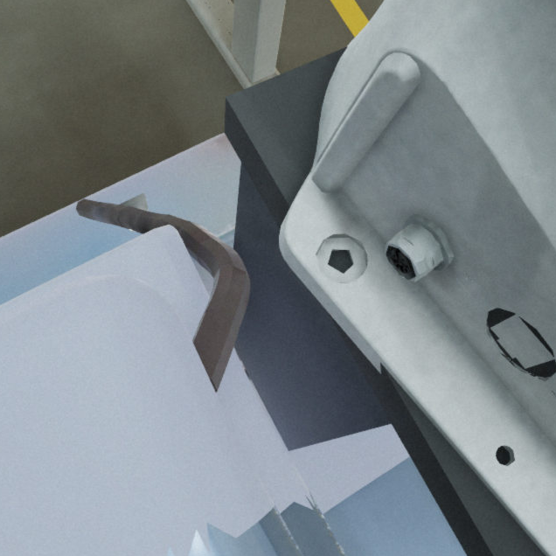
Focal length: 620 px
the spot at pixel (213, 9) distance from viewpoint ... 46 inches
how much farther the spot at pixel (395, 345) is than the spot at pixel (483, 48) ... 3 inches
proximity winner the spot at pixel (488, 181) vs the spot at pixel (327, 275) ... the spot at pixel (488, 181)
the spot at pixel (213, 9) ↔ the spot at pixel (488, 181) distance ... 46 inches
